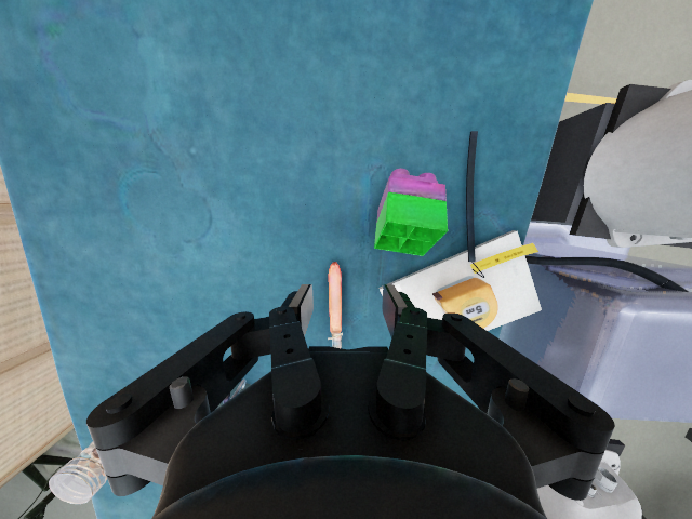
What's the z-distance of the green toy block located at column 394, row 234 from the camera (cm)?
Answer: 23.8
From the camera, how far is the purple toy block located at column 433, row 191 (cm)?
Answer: 22.6
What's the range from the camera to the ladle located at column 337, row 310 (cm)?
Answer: 29.8
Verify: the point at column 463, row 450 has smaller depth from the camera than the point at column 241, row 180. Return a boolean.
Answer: true
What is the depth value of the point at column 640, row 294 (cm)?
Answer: 29.4
